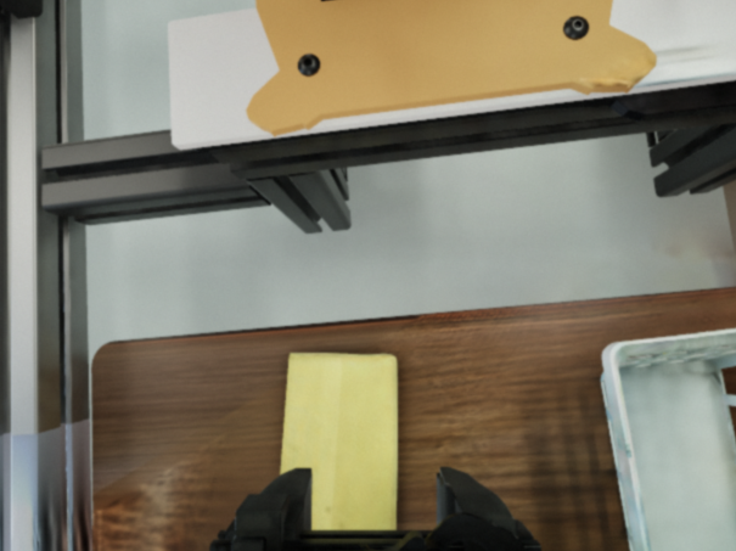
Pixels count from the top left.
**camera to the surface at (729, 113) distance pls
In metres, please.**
0.193 m

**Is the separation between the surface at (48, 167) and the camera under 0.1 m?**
no

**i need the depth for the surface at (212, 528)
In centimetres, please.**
25.1 cm

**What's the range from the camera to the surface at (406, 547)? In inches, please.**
4.6 in

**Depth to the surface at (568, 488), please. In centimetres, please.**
23.5 cm

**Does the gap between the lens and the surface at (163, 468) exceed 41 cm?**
no

